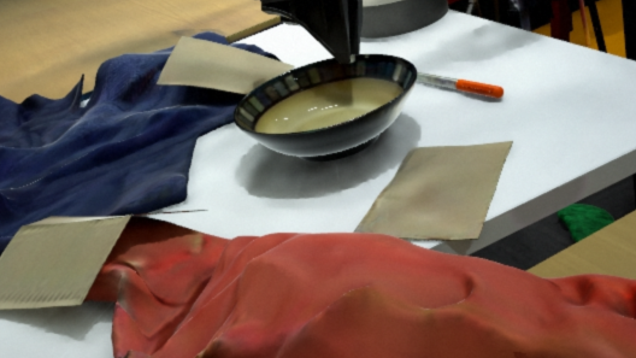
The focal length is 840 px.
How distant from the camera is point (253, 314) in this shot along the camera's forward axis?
0.545 metres

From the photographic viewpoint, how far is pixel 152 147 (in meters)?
1.041

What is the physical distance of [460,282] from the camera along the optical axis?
0.512 m

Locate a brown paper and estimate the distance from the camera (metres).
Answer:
(420,194), 0.774 metres

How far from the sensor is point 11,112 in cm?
126.5

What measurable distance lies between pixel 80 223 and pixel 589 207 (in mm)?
1434

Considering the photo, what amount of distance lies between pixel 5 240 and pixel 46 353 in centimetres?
21.4

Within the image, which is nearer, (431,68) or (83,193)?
(83,193)

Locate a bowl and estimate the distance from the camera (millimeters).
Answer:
(311, 109), 974 millimeters

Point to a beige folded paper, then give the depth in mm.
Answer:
(64,252), 777 mm

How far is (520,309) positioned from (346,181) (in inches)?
15.08

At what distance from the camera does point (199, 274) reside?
73.5 centimetres

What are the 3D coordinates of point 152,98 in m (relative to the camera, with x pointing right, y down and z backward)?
(-0.239, -0.116, -1.203)

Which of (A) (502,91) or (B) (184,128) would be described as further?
(B) (184,128)

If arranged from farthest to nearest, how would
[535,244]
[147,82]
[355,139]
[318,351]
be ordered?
[535,244] → [147,82] → [355,139] → [318,351]

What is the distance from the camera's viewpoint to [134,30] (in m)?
1.580

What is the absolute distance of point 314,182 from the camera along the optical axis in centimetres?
85.2

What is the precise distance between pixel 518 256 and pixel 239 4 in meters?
0.850

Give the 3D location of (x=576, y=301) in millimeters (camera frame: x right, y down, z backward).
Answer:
(152, 72, -493)

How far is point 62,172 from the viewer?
1030 millimetres

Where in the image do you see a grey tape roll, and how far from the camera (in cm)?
(396, 12), 117.3 cm
